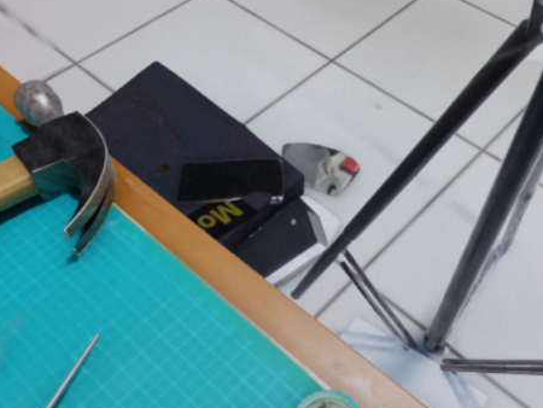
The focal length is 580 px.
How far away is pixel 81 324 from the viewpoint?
257 millimetres

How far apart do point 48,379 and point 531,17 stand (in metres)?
0.308

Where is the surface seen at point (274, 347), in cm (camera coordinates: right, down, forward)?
(0.1, 6.1, 24.8)

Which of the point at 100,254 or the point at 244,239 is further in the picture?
the point at 244,239

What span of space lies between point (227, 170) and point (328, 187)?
0.149m

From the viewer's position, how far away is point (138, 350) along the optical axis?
0.249 metres

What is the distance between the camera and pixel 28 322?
0.259 meters

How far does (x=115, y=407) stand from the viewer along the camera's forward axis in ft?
0.771

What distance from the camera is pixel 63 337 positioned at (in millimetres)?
254

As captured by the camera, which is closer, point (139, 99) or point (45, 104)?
point (45, 104)

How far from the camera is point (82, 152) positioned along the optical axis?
288 mm

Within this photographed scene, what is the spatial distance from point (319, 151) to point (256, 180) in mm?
127

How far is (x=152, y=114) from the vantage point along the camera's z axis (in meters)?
0.852

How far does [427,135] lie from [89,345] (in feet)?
0.930

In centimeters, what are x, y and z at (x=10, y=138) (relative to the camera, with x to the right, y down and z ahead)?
(-14.0, -3.5, 32.4)

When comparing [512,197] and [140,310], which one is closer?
[140,310]

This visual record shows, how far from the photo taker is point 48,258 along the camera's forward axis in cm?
27.8
